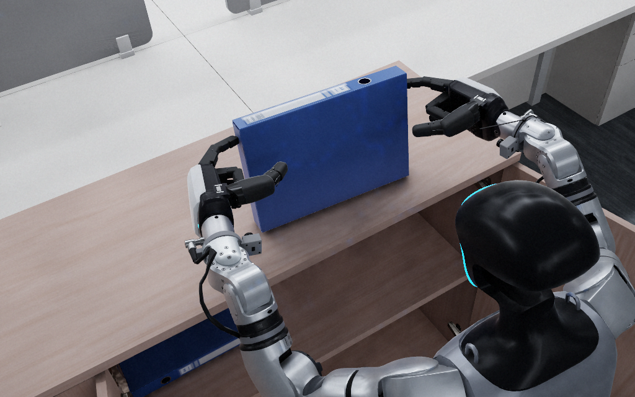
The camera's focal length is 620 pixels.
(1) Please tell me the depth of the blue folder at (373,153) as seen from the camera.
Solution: About 1.15 meters.
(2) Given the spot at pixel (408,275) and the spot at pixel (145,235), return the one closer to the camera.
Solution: The spot at pixel (145,235) is nearer the lens.
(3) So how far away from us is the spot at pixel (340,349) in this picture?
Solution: About 1.44 meters from the camera.
